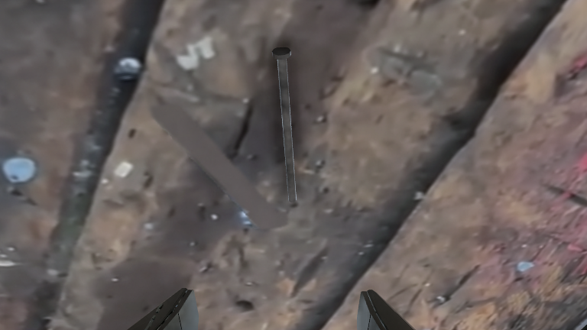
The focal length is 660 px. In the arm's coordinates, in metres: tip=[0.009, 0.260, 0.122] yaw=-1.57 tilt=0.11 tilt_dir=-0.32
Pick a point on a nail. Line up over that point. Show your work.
Nail: at (281, 56)
Where the gripper would land: (275, 194)
Offset right in the picture ~ 0.002 m
Offset up in the picture ~ 0.042 m
Picture right, in the arm's axes = (cos(yaw), sin(yaw)) = (cos(-1.57), sin(-1.57)) = (0.001, -1.000)
Picture up, in the arm's axes = (-sin(yaw), cos(yaw)) = (1.000, 0.001)
Move = offset right * picture right + offset up * picture up = 0.002 * (0.001, -1.000) + 0.042 * (1.000, 0.001) = (0.042, -0.002) m
Goal = tip + move = (0.009, 0.260) + (0.042, -0.002) = (0.051, 0.258) m
Length of the move = sqrt(0.042**2 + (-0.002)**2) = 0.042 m
Lined up already (within 0.02 m)? 0.042 >= 0.02, so no
